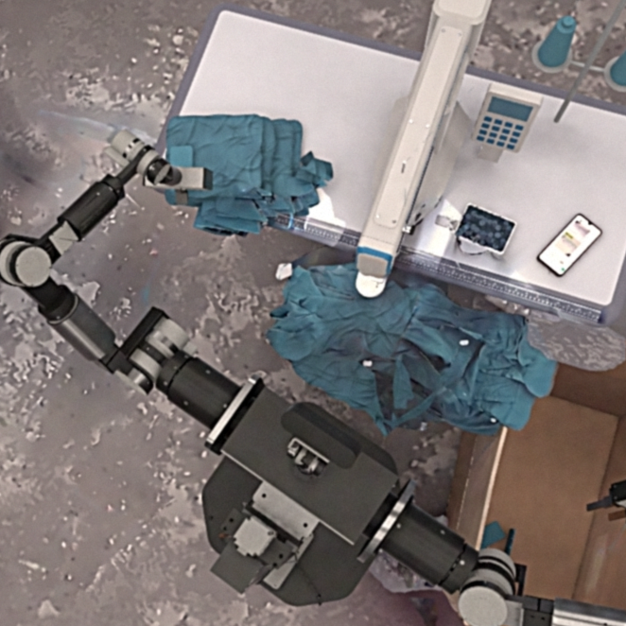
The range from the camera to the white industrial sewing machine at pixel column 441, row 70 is 1.7 m.
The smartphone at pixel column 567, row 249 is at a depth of 2.0 m.
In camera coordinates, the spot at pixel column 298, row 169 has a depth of 2.1 m.
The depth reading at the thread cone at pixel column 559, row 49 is 1.8 m.
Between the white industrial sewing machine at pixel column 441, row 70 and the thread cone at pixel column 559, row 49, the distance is 0.3 m.
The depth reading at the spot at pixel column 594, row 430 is 2.6 m.
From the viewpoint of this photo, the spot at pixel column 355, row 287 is 2.0 m away.
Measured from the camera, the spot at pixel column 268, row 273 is 2.8 m away.
